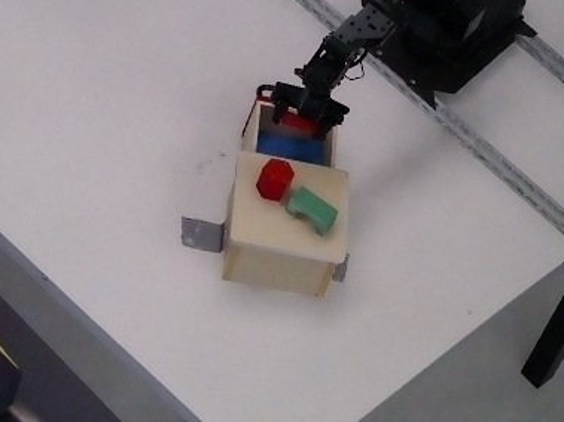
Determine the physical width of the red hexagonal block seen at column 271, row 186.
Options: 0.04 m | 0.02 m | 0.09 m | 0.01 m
0.04 m
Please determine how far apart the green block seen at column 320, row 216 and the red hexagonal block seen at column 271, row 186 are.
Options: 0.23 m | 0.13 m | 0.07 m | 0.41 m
0.07 m
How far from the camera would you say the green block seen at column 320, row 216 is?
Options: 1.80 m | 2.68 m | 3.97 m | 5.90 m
3.97 m
